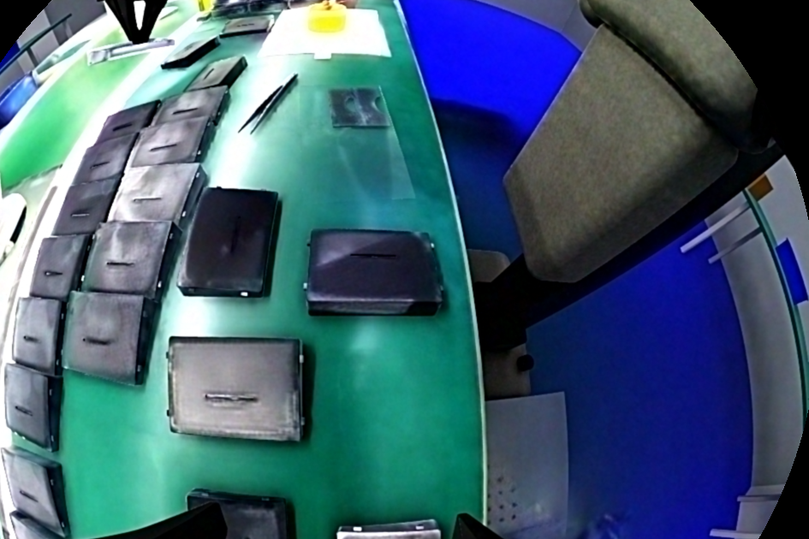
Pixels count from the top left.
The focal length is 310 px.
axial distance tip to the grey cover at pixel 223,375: 7.5 cm
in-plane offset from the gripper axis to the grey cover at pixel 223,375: 6.8 cm to the left; 2.5 cm up
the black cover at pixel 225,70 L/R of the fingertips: left
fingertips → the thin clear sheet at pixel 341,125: 28.0 cm
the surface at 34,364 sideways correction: 24.5 cm to the left
